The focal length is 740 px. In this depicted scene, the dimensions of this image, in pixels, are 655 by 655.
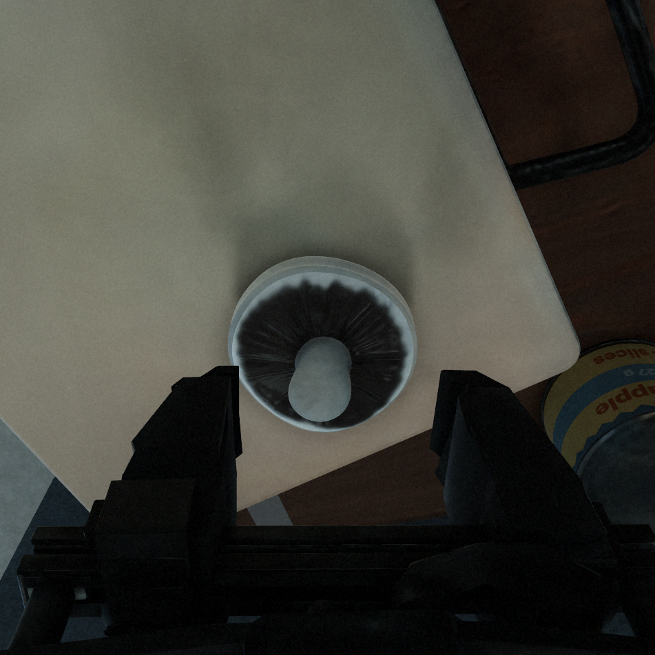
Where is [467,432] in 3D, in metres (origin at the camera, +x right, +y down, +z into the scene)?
(0.024, 0.018, 0.129)

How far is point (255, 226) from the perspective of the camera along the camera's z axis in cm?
18.1

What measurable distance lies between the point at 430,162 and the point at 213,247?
0.06m

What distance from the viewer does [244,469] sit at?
21.5cm

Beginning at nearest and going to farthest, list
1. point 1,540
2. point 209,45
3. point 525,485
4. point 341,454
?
point 525,485
point 209,45
point 341,454
point 1,540

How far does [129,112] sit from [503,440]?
0.358 feet

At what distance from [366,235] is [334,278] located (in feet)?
0.07

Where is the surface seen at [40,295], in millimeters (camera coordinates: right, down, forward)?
(-73, -8, 190)

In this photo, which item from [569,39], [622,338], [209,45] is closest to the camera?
[209,45]

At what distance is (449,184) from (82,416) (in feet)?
0.39

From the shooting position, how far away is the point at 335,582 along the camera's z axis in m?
0.11

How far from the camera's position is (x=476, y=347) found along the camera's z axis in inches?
7.69

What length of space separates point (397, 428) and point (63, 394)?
9.2 cm

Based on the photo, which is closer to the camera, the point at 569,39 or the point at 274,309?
the point at 274,309

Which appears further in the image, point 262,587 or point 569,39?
point 569,39

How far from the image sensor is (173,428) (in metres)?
0.13

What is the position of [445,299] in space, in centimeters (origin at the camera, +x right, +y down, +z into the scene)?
(3.0, -0.7, 18.9)

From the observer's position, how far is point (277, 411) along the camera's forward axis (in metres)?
0.18

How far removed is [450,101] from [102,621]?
0.30 metres

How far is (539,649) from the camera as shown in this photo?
0.308 ft

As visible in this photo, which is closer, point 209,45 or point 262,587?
point 262,587

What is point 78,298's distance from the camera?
19.1 centimetres

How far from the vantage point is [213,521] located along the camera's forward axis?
0.362 ft
